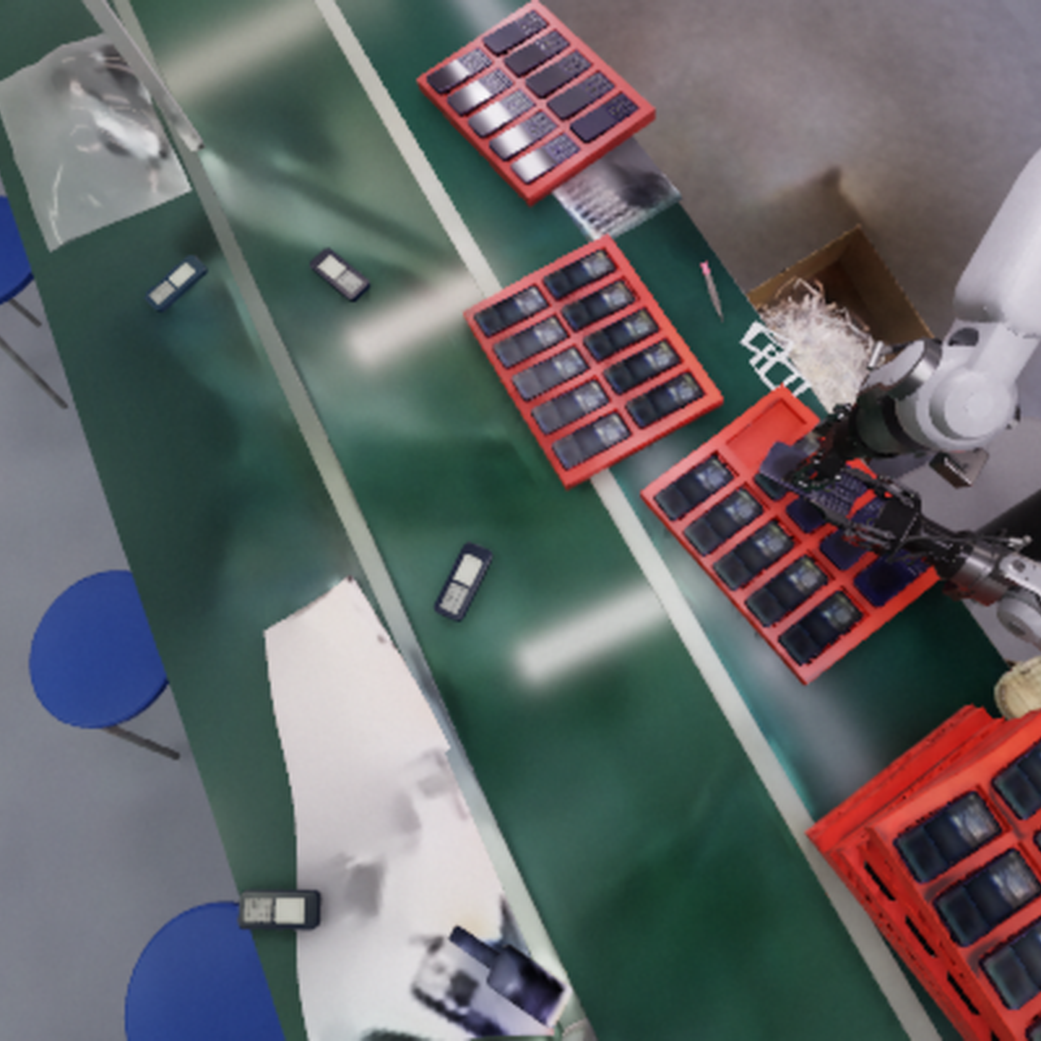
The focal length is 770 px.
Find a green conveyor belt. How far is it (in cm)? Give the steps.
Location: (571, 740)
Edge pixels: (395, 591), (590, 480)
Apparent size = sqrt((590 - 395)^2 + (591 - 480)^2) = 224 px
Physical size: about 36.8 cm
Depth = focal length * physical size / apparent size = 770 * 36.8 / 224 = 126.5 cm
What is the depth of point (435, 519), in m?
1.287
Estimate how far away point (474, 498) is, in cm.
129.0
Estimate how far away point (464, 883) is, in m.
1.113
